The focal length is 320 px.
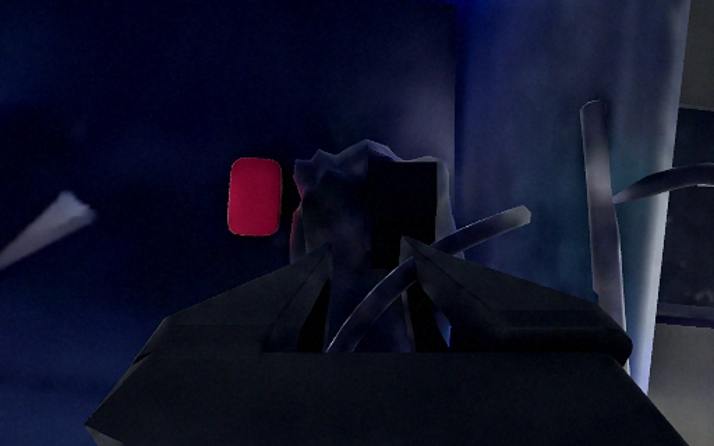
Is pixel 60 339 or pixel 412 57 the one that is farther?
pixel 412 57

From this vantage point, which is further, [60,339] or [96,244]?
[96,244]

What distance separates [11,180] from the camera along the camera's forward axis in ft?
0.73

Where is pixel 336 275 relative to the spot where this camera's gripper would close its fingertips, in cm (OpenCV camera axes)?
(-1.3, 1.3, 2.6)

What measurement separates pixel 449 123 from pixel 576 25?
0.11 meters

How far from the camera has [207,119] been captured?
9.22 inches

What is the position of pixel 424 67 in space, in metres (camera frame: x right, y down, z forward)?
(0.051, -0.117, 0.238)

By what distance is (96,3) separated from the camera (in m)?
0.25

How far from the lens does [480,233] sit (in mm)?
98

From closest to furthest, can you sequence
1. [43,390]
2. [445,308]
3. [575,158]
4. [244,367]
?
[244,367] → [445,308] → [575,158] → [43,390]

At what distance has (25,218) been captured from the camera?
0.696 ft

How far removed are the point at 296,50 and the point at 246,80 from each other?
0.147 feet

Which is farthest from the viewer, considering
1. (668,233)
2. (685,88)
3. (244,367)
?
(668,233)

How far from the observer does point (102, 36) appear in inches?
9.71

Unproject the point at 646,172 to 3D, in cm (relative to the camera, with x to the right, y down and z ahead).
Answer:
(8.5, -1.5, 9.3)

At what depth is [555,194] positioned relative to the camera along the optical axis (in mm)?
116

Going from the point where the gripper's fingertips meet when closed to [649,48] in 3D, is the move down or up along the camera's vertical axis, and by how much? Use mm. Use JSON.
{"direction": "up", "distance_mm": 63}

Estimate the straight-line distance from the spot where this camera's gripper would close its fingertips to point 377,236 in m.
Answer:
0.02

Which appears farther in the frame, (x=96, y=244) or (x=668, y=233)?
(x=668, y=233)

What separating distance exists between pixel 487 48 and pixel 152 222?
9.56 inches

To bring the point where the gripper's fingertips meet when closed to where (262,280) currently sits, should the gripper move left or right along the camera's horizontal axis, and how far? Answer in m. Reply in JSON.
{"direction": "left", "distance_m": 0.025}

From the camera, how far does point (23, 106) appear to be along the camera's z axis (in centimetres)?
23.7

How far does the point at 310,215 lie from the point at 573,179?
103 mm

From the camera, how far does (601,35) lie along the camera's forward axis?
102 mm

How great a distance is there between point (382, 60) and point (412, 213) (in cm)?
15.8

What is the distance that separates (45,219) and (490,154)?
11.27 inches

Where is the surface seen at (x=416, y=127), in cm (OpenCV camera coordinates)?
(4.2, -6.8, 22.6)
